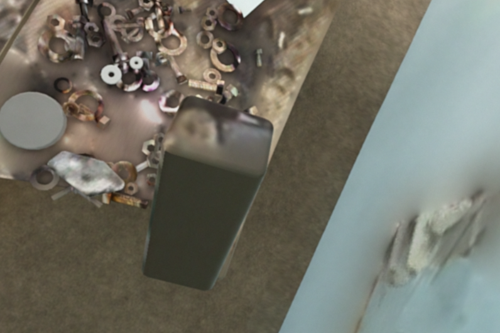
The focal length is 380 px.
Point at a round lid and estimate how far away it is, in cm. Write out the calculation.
Position in the image: (16, 118)
Edges: (32, 92), (32, 149)
Apparent size = 149 - 92 = 57 px
Real size ≈ 6.5 cm
Depth = focal length * real size / apparent size = 380 * 6.5 / 57 = 43.3 cm
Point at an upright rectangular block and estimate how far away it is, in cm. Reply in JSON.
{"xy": [183, 248], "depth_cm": 38.6}
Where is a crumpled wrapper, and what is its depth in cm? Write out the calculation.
Position in the image: (71, 167)
Edges: (60, 152), (112, 191)
Apparent size = sqrt((112 - 60)^2 + (191 - 152)^2) = 65 px
Real size ≈ 7.3 cm
Depth = focal length * real size / apparent size = 380 * 7.3 / 65 = 42.7 cm
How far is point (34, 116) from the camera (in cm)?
42.5
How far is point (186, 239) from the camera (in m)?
0.375
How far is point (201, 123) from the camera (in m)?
0.321
